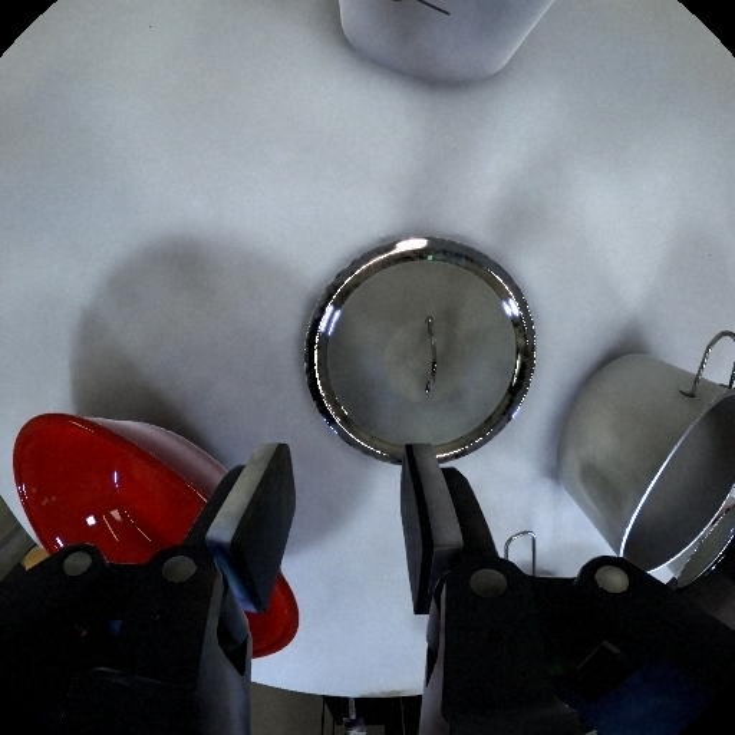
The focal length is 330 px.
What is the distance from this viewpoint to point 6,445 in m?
0.153

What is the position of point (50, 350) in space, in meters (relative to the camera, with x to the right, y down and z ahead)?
(-0.187, -0.010, 0.132)

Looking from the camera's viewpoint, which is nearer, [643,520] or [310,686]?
[643,520]

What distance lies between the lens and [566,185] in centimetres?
11.4

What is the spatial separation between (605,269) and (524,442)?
94 millimetres

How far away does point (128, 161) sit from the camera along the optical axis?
107 millimetres

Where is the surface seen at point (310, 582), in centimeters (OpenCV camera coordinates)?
(-3.5, 13.4, 17.5)

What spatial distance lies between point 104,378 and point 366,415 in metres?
0.140

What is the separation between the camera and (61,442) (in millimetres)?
106

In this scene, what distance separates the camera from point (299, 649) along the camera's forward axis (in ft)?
0.670

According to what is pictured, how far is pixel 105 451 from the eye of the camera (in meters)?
0.136

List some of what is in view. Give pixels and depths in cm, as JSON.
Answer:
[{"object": "tall silver pot", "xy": [662, 454], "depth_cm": 7.9}]

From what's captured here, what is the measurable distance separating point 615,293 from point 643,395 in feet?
0.179

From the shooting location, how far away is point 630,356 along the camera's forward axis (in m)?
0.128

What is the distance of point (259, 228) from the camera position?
12.0 centimetres

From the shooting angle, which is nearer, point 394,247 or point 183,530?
point 394,247

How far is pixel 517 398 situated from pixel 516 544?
10.2 cm

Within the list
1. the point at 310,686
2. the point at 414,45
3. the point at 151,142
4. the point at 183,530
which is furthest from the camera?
the point at 310,686
